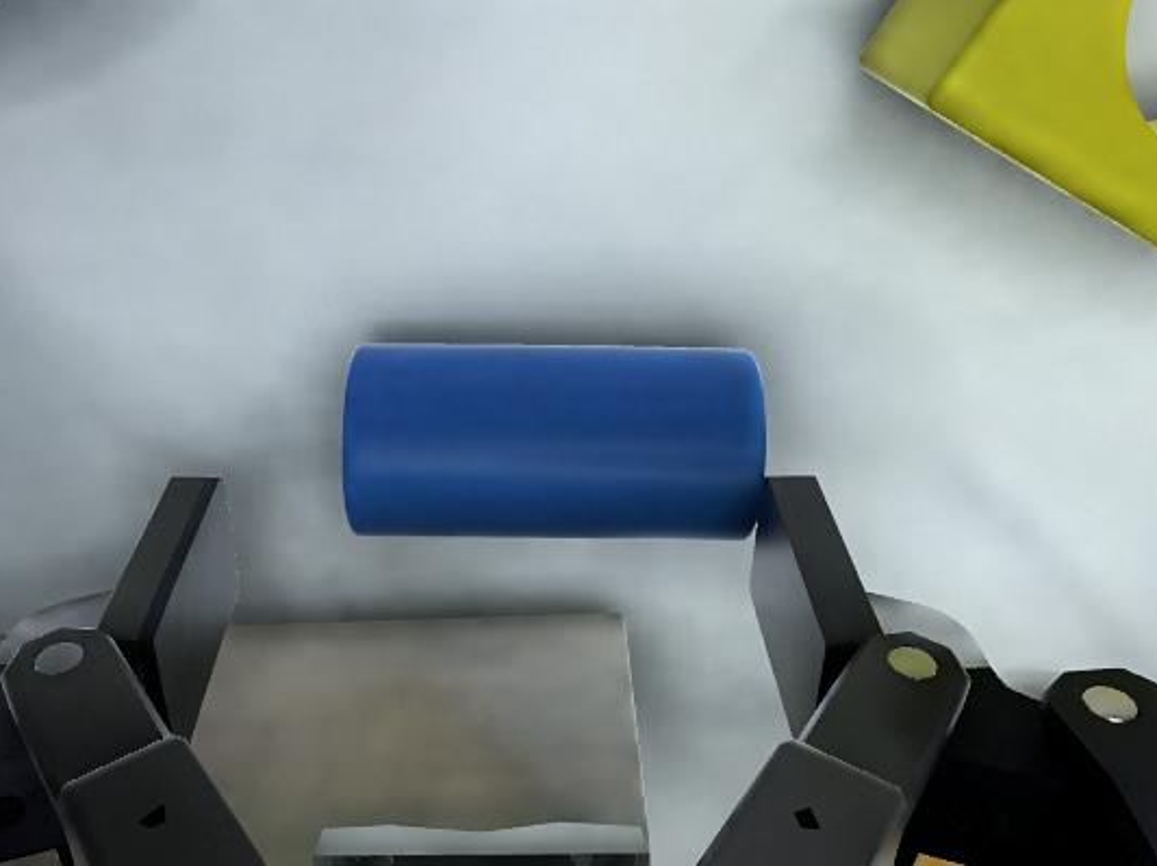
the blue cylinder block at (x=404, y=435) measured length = 6.1 cm
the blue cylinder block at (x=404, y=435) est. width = 2.9 cm
